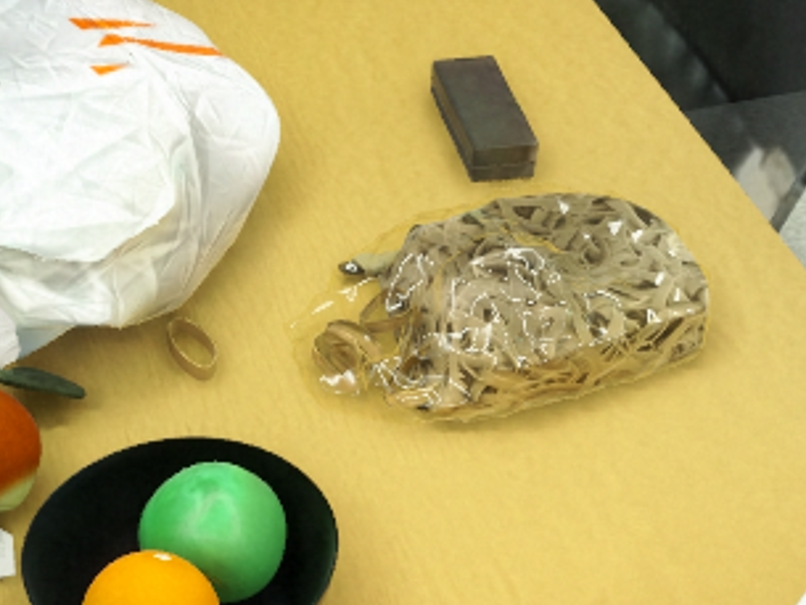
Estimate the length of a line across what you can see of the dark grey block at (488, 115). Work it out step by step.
Actual span ≈ 5.7 cm
Edge pixels: (449, 134), (517, 103)
Span in the image = √((517 - 449)² + (134 - 103)²) = 75 px
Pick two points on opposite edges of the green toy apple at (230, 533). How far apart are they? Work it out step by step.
Actual span ≈ 7.9 cm
Edge pixels: (159, 489), (279, 564)
Span in the image = √((279 - 159)² + (564 - 489)²) = 142 px
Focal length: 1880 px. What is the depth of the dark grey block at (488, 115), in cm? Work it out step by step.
Depth = focal length · actual span / span in the image = 1880 · 5.7 / 75 = 142.9 cm
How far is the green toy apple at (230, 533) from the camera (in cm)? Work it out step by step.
Depth = focal length · actual span / span in the image = 1880 · 7.9 / 142 = 104.6 cm
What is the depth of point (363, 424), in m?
1.200
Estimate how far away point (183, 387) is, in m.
1.215
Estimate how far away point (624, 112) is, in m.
1.479
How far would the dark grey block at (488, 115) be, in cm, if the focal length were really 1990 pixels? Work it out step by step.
Depth = focal length · actual span / span in the image = 1990 · 5.7 / 75 = 151.2 cm
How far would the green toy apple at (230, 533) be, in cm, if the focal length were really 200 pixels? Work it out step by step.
Depth = focal length · actual span / span in the image = 200 · 7.9 / 142 = 11.1 cm
